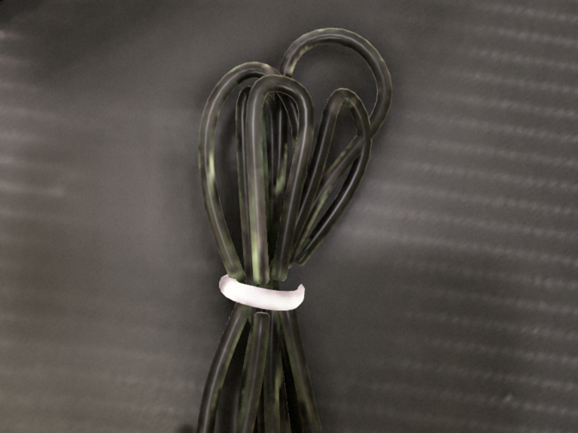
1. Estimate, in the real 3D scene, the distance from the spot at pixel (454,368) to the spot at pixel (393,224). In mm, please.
35 mm
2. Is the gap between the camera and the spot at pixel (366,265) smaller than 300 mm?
yes
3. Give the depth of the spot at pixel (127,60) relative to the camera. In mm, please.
138 mm
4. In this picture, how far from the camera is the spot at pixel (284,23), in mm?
140 mm
